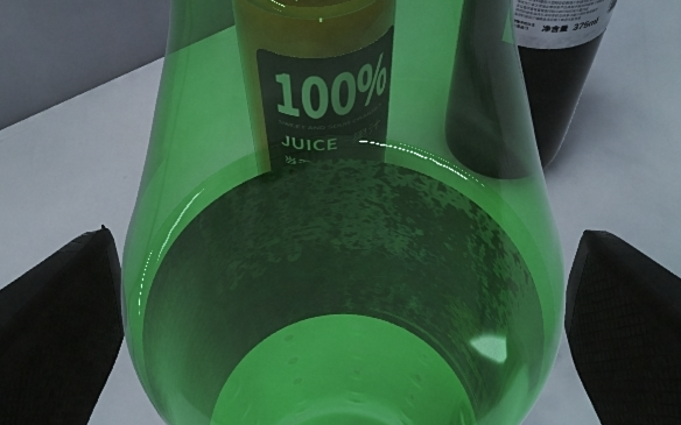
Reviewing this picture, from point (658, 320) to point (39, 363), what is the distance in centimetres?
9.2

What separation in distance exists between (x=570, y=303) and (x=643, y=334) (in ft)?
0.09

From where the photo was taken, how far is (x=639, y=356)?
0.10m

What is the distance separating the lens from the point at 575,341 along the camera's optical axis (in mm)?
124

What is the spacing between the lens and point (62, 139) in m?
0.34

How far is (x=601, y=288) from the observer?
0.366ft

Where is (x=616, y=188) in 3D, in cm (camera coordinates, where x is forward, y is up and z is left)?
(31.8, 1.2, -13.6)

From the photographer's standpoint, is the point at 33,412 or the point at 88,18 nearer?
the point at 33,412

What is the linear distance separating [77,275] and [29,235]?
0.722 feet

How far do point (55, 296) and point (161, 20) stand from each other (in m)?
0.30

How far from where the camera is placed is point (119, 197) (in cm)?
31.6

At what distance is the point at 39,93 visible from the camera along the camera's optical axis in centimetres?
34.8

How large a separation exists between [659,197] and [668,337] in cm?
25.0

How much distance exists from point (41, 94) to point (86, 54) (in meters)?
0.03

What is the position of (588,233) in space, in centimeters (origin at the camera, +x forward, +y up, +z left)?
(12.1, -0.4, -4.7)

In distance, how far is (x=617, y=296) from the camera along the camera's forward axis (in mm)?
106

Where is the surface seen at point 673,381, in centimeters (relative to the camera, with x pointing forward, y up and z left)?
(9.0, -2.3, -4.6)

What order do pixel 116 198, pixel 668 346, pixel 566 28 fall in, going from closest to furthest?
pixel 668 346 < pixel 566 28 < pixel 116 198

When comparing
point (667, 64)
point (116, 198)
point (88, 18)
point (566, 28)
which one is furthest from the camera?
point (667, 64)

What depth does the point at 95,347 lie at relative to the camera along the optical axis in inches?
4.56

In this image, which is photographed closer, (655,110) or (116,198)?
(116,198)

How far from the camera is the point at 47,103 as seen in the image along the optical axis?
0.35 metres

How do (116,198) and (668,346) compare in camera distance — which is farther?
(116,198)
